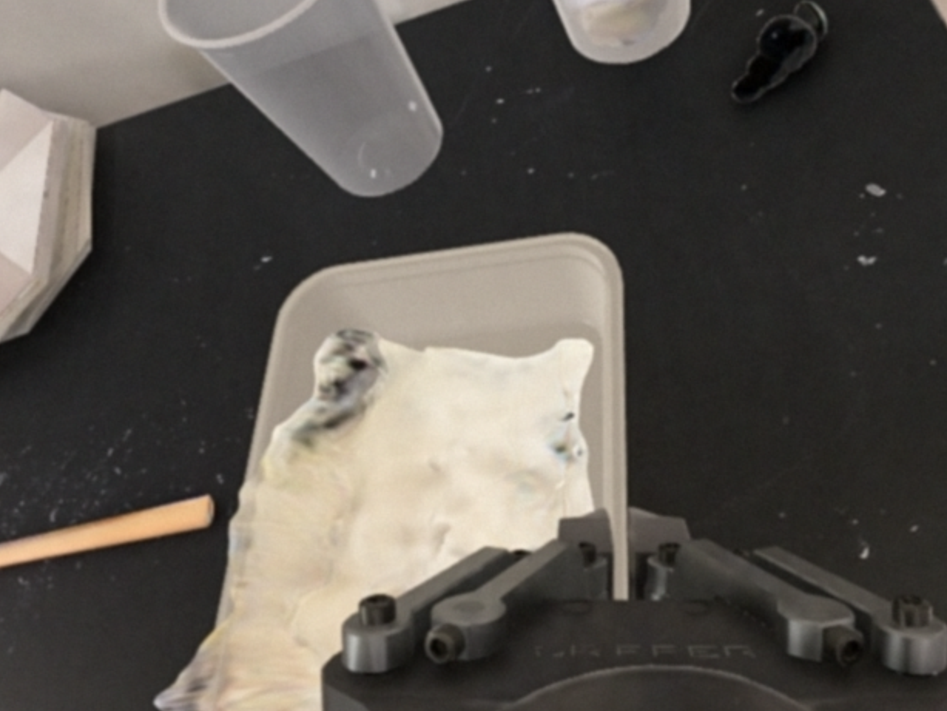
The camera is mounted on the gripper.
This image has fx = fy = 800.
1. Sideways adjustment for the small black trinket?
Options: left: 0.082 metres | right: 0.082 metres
right: 0.082 metres
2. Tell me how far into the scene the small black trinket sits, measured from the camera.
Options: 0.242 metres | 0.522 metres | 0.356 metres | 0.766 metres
0.356 metres
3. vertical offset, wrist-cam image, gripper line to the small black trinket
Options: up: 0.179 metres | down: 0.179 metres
up: 0.179 metres
